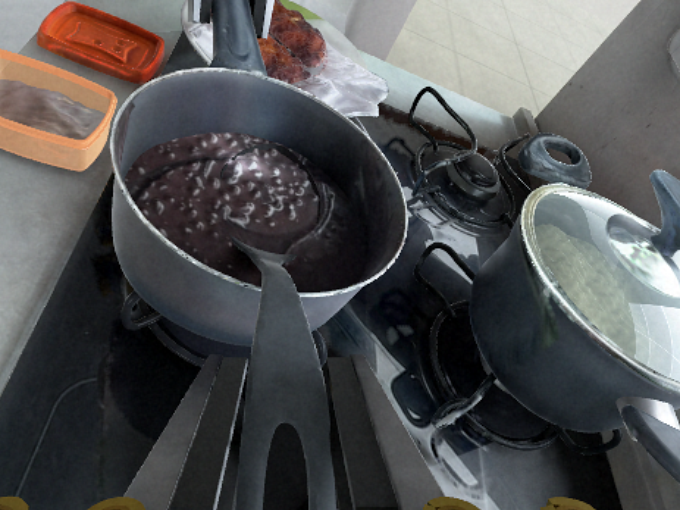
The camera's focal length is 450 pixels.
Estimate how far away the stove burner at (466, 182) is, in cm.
51.1
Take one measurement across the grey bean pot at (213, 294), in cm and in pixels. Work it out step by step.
True span: about 16.1 cm
Edge pixels: (139, 87), (337, 310)
Span in pixels = sqrt((337 - 139)^2 + (310 - 87)^2) = 298 px
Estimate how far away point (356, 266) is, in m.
0.29
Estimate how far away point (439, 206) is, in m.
0.51
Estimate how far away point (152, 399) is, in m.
0.30
